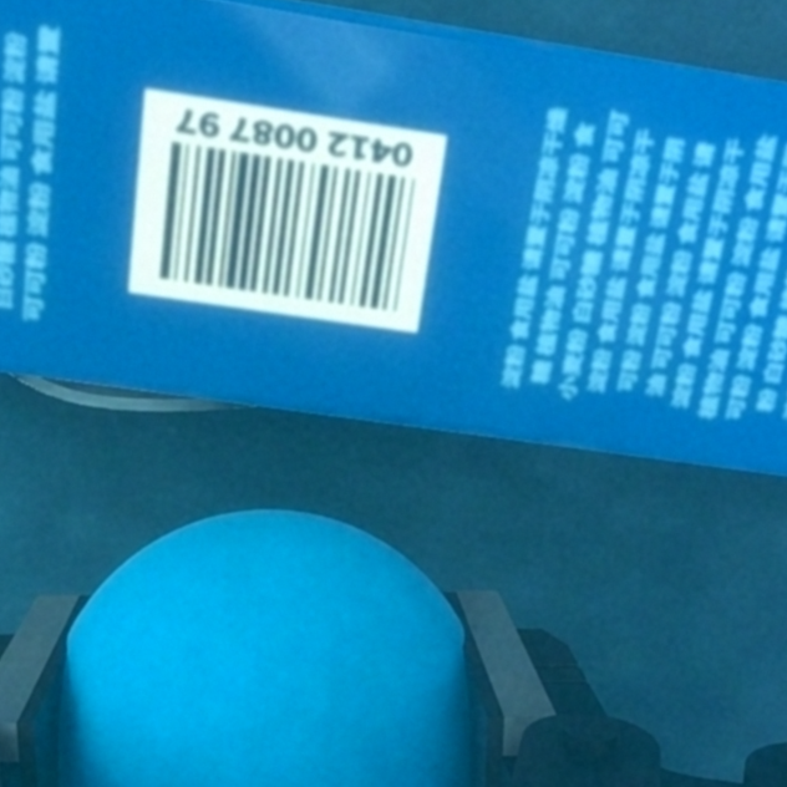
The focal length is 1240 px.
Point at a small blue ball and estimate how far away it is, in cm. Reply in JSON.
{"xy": [202, 714], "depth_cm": 11.7}
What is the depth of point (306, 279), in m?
0.145
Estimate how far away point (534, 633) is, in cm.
14.7
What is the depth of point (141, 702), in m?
0.120
